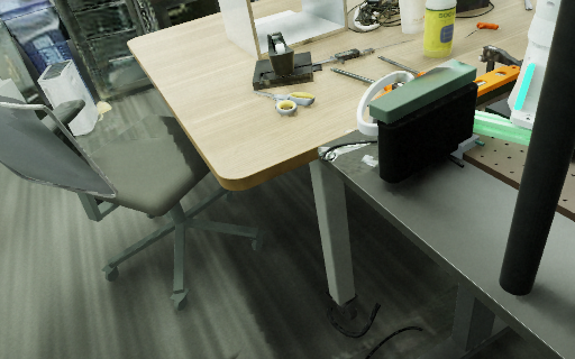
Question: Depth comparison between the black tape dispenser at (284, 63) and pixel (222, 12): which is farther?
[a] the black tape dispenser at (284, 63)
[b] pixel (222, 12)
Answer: b

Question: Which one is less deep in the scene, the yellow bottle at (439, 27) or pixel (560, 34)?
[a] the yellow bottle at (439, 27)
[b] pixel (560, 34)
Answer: b

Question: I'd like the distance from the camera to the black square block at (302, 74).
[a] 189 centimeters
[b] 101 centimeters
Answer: b

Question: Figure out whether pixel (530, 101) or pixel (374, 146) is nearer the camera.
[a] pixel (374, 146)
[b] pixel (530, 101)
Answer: b

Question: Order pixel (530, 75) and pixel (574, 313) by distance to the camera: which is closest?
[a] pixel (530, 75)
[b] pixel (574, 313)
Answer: b

